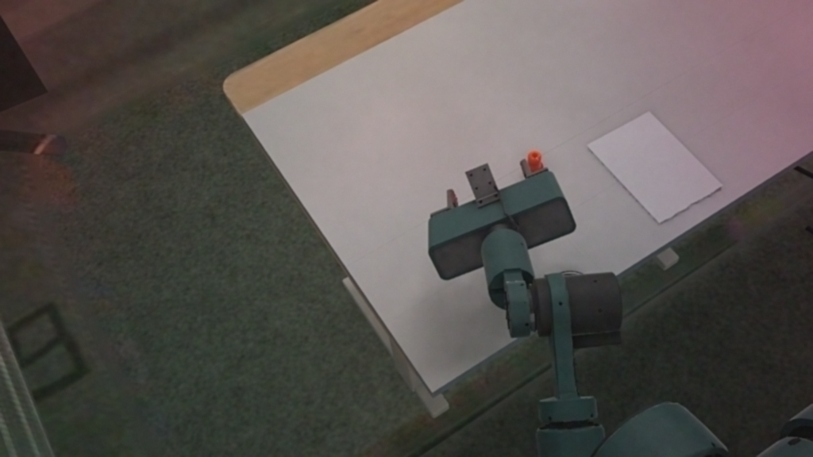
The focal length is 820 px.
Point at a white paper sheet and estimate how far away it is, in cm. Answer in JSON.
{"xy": [631, 158], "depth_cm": 108.5}
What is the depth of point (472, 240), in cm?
86.4
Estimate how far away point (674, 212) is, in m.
1.036
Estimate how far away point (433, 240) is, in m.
0.877
